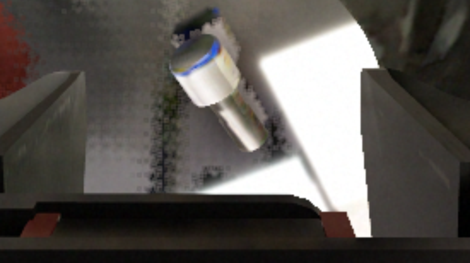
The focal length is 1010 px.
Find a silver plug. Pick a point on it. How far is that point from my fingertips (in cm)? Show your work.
Where the fingertips would meet: pixel (227, 139), depth ≈ 18.3 cm
Silver plug: pixel (205, 77), depth ≈ 27.4 cm
Forward = object depth - fingertip depth = 27.4 - 18.3 = 9.1 cm
Right of the fingertips ≈ -0.5 cm
Down from the fingertips ≈ -0.7 cm
Straight-line distance = √(forward² + right² + down²) = √(9.1² + (-0.5)² + (-0.7)²) = 9.1 cm
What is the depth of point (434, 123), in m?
0.13
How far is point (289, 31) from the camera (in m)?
0.28
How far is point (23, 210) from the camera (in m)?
0.10
